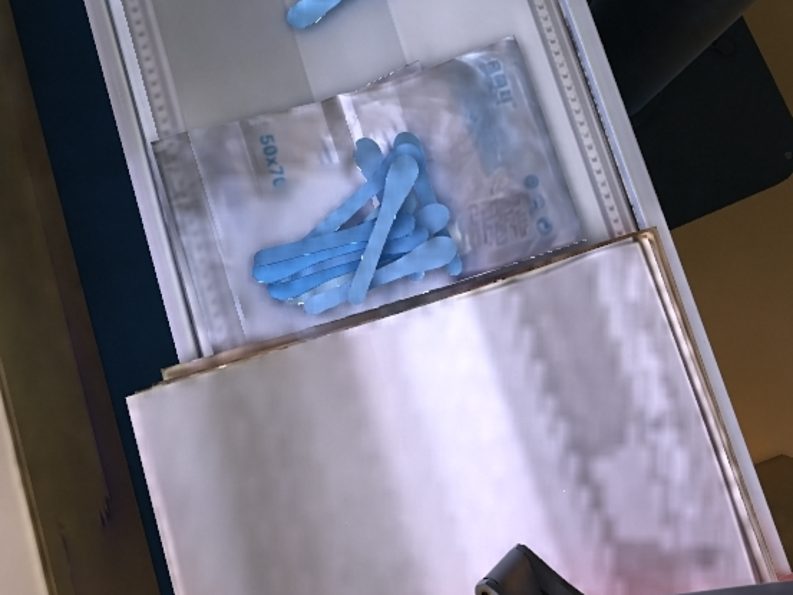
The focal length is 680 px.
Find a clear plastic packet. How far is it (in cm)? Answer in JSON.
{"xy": [518, 191], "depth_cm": 53.5}
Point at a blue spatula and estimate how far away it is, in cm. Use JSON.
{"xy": [301, 12], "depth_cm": 56.9}
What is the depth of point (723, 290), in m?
1.31
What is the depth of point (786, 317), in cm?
131.0
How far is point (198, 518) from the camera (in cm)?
42.7
